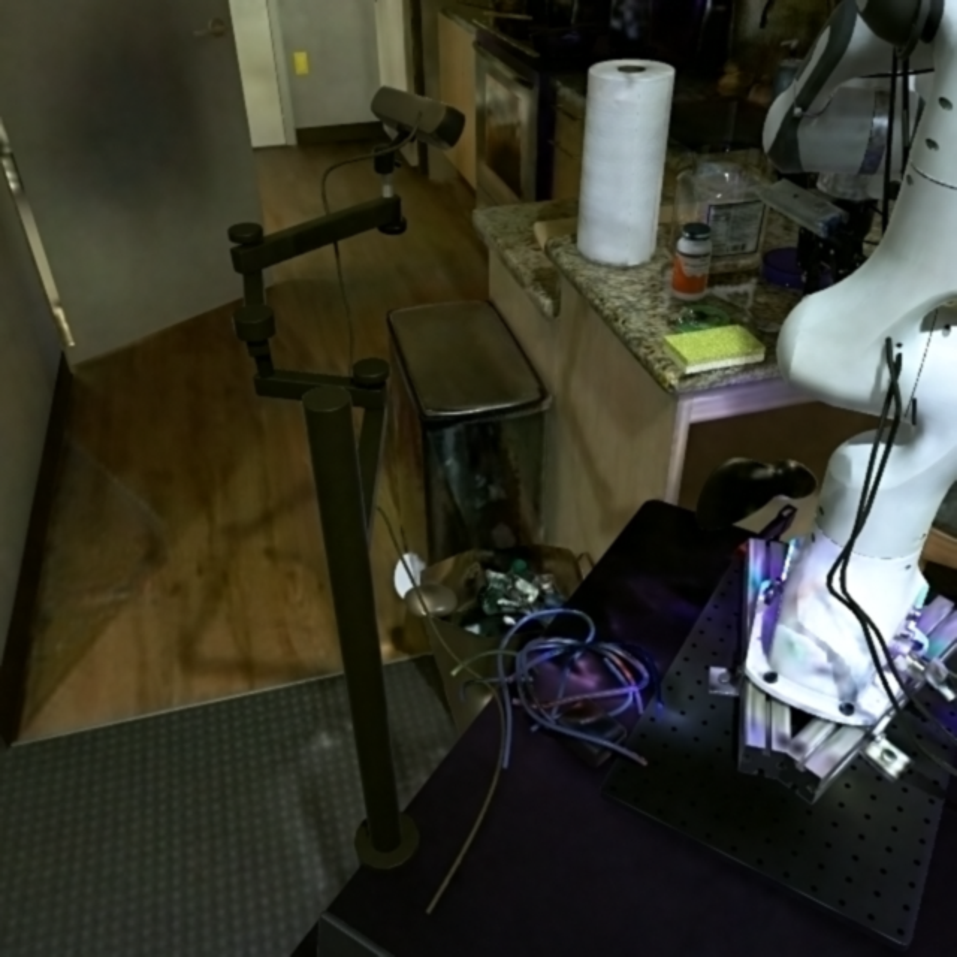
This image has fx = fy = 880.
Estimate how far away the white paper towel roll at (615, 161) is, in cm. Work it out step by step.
Actual size: about 12.4 cm
Edge pixels: (583, 159), (663, 165)
Size in pixels = sqrt((663 - 583)^2 + (165 - 159)^2) = 80 px
Depth = focal length * actual size / size in pixels = 880 * 12.4 / 80 = 136.4 cm
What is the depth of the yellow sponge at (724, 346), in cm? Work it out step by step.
Actual size: about 12.2 cm
Edge pixels: (668, 356), (759, 341)
Size in pixels = sqrt((759 - 668)^2 + (356 - 341)^2) = 92 px
Depth = focal length * actual size / size in pixels = 880 * 12.2 / 92 = 116.7 cm
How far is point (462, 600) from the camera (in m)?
1.85
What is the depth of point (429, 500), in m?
1.79
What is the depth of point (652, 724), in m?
0.97
